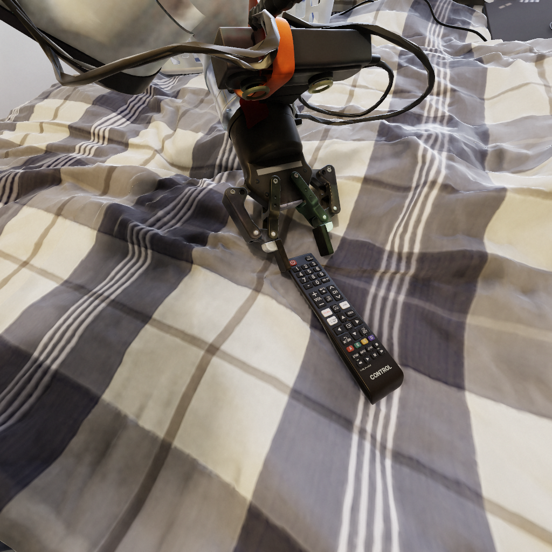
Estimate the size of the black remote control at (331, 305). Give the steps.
Real size ≈ 16.6 cm
Edges: (298, 256), (390, 393)
Size in the image = √((390 - 298)² + (393 - 256)²) = 165 px
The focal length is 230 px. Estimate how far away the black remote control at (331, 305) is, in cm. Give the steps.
Distance from the camera = focal length × real size / size in the image = 230 × 16.6 / 165 = 23.1 cm
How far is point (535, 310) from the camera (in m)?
0.215
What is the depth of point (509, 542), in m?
0.148
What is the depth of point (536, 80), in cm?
37.4
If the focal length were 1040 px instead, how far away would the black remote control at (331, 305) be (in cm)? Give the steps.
Distance from the camera = focal length × real size / size in the image = 1040 × 16.6 / 165 = 104.6 cm
